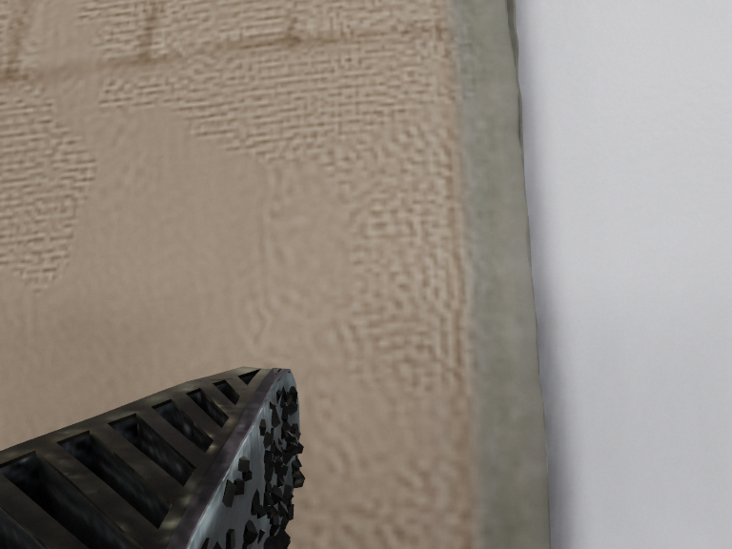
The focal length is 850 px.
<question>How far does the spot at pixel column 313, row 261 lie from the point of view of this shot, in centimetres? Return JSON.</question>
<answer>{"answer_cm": 15}</answer>
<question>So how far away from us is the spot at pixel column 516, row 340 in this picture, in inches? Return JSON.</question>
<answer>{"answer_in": 5}</answer>
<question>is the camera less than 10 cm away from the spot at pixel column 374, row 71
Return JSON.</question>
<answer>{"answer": false}</answer>
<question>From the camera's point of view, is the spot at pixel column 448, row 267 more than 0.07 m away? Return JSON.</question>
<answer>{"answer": true}</answer>
